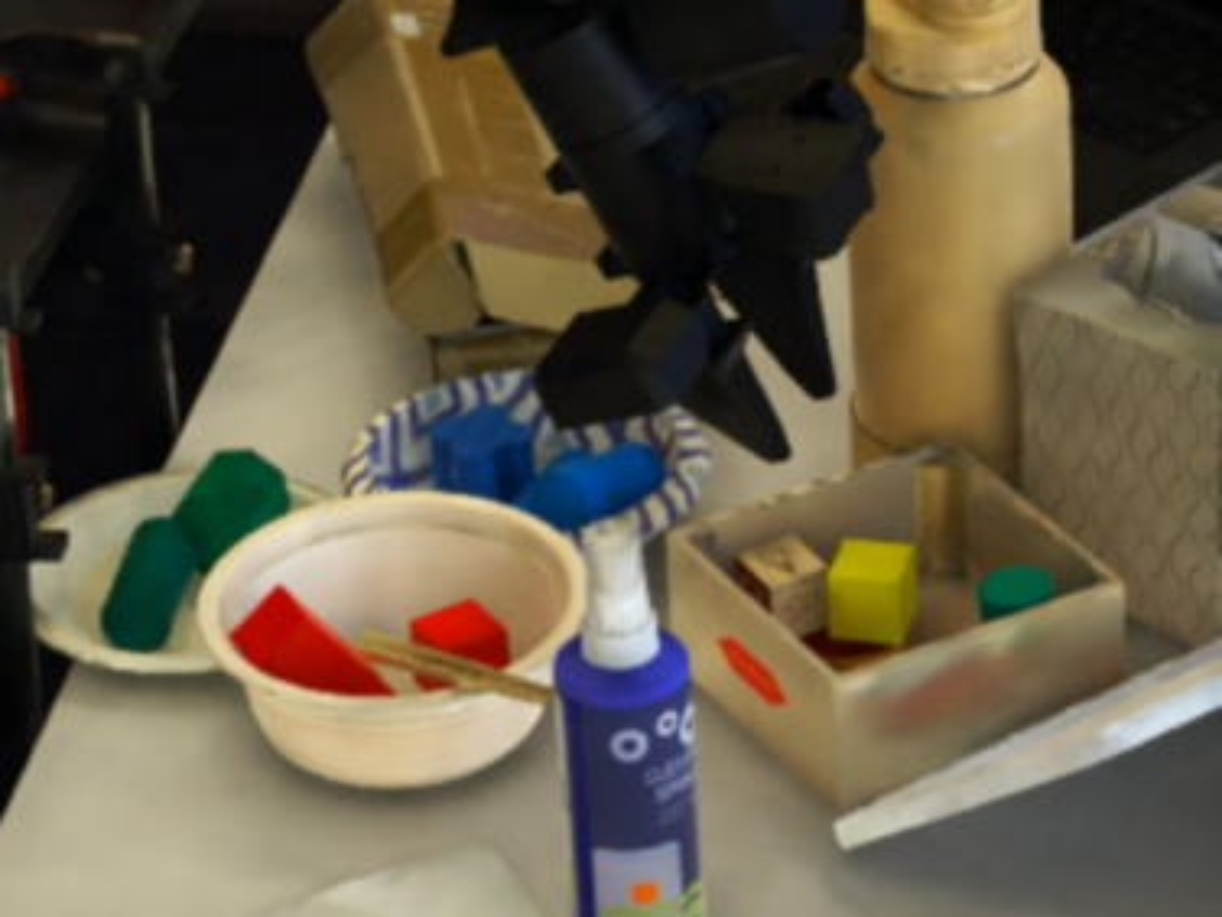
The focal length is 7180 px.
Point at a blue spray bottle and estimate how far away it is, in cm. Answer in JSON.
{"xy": [628, 730], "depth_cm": 261.1}
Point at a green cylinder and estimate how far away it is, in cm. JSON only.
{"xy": [157, 573], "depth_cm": 290.5}
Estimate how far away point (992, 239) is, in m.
2.85
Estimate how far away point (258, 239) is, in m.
4.72
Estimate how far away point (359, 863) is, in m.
2.77
